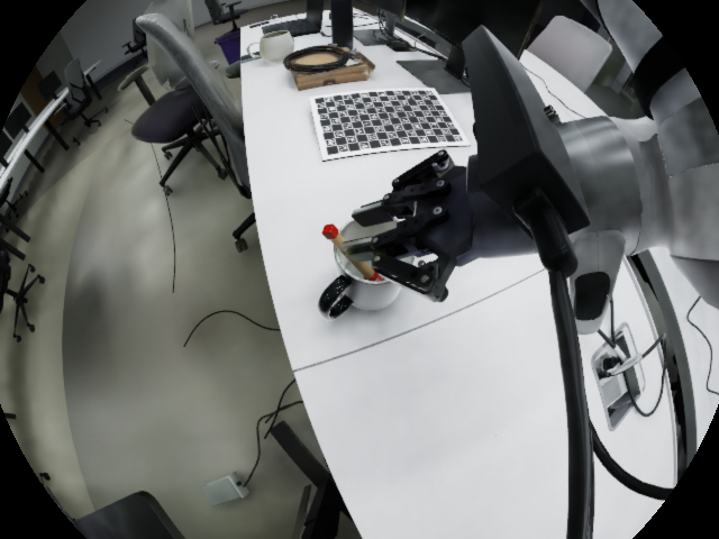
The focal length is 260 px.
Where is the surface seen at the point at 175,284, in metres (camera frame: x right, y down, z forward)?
(-0.925, 0.076, 1.108)

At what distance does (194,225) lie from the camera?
1249 millimetres

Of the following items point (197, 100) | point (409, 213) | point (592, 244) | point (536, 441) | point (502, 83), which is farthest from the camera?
point (197, 100)

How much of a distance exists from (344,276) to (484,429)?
26.5cm

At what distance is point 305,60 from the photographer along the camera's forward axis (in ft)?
1.84

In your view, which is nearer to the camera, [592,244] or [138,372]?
[592,244]

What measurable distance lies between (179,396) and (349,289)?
1.15 m

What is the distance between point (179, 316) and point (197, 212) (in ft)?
1.96

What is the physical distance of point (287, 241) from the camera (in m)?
0.37

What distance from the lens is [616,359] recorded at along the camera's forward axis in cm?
29.1

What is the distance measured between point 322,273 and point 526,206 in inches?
12.31

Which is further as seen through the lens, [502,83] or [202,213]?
[202,213]

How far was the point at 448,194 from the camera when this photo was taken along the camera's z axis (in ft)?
0.59

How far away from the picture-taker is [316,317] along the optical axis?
1.079ft

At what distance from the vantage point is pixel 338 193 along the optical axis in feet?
1.34

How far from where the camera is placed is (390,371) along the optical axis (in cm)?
30.3

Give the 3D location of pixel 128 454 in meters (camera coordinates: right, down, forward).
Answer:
(-1.170, 0.936, 0.728)
